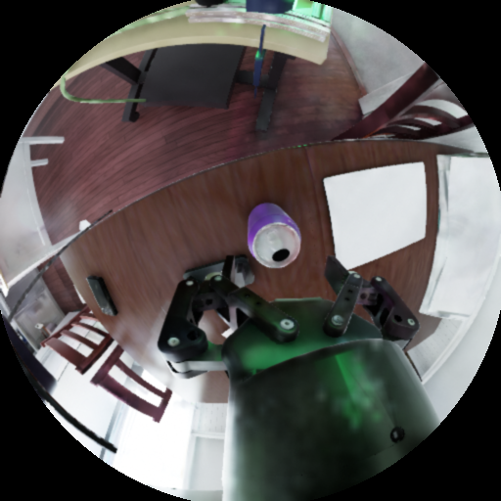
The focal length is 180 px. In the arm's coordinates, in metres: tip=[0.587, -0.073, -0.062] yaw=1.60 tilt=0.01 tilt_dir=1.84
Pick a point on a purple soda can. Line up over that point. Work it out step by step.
Purple soda can: at (275, 233)
Spot straight below the gripper: (275, 246)
Gap right in the picture ≈ -0.002 m
Gap up in the picture ≈ 0.015 m
Picture right, in the arm's axes = (cos(yaw), sin(yaw)) = (cos(1.60), sin(1.60)) = (-0.029, 1.000)
Picture up, in the arm's axes = (-sin(yaw), cos(yaw)) = (-1.000, -0.029)
Move = gap right × picture right + gap up × picture up = -0.002 × (-0.029, 1.000) + 0.015 × (-1.000, -0.029) = (-0.015, -0.002) m
Goal = tip + move = (0.587, -0.073) + (-0.015, -0.002) = (0.572, -0.075) m
Distance to move = √((-0.015)² + (-0.002)²) = 0.015 m
Lined up to begin with (within 0.02 m)? 0.015 < 0.02, so yes
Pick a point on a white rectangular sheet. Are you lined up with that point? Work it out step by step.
White rectangular sheet: at (365, 210)
Spot straight below the gripper: (275, 246)
Gap right in the picture ≈ 0.198 m
Gap up in the picture ≈ 0.031 m
Picture right, in the arm's axes = (cos(yaw), sin(yaw)) = (cos(1.60), sin(1.60)) = (-0.029, 1.000)
Picture up, in the arm's axes = (-sin(yaw), cos(yaw)) = (-1.000, -0.029)
Move = gap right × picture right + gap up × picture up = 0.198 × (-0.029, 1.000) + 0.031 × (-1.000, -0.029) = (-0.037, 0.197) m
Goal = tip + move = (0.587, -0.073) + (-0.037, 0.197) = (0.550, 0.124) m
Distance to move = √((-0.037)² + 0.197²) = 0.200 m
Lined up (within 0.02 m)? 0.200 ≥ 0.02, so no
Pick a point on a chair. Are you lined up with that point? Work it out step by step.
Chair: at (388, 118)
Spot straight below the gripper: (275, 246)
Gap right in the picture ≈ 0.195 m
Gap up in the picture ≈ 0.205 m
Picture right, in the arm's axes = (cos(yaw), sin(yaw)) = (cos(1.60), sin(1.60)) = (-0.029, 1.000)
Picture up, in the arm's axes = (-sin(yaw), cos(yaw)) = (-1.000, -0.029)
Move = gap right × picture right + gap up × picture up = 0.195 × (-0.029, 1.000) + 0.205 × (-1.000, -0.029) = (-0.211, 0.189) m
Goal = tip + move = (0.587, -0.073) + (-0.211, 0.189) = (0.376, 0.116) m
Distance to move = √((-0.211)² + 0.189²) = 0.283 m
Lined up (within 0.02 m)? 0.283 ≥ 0.02, so no
